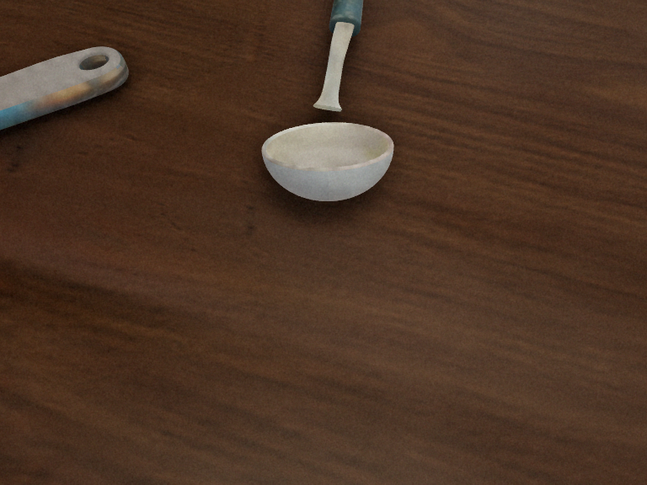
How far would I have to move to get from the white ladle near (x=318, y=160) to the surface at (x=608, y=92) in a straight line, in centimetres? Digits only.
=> 14
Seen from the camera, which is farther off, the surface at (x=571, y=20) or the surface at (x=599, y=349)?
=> surface at (x=571, y=20)
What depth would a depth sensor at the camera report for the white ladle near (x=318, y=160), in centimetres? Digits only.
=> 20
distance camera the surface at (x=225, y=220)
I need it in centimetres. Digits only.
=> 18
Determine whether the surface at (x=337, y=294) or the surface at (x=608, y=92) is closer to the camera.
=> surface at (x=337, y=294)
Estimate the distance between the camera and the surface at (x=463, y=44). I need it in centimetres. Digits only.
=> 23
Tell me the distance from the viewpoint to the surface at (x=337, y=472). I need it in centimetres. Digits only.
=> 15
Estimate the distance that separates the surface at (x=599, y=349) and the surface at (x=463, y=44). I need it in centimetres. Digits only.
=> 14
